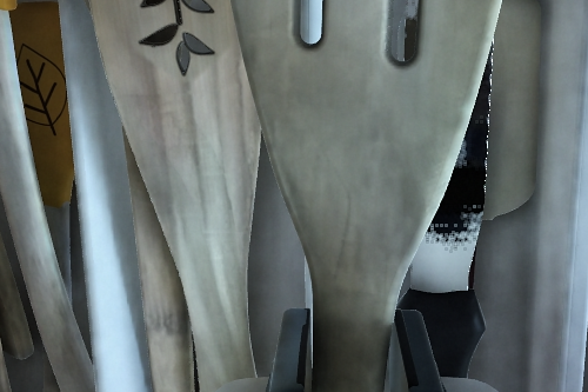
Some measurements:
- Which direction, up or down in its own view, must the hand go to point right at the utensil at (72, 361)?
- down
- How far is the utensil at (72, 361) laterally from where the fingertips are? Measure in mm.
- left 123 millimeters
- How far forward is the utensil at (72, 361), measured from the fingertips along where the gripper points? Measure in mm.
- 108 millimeters
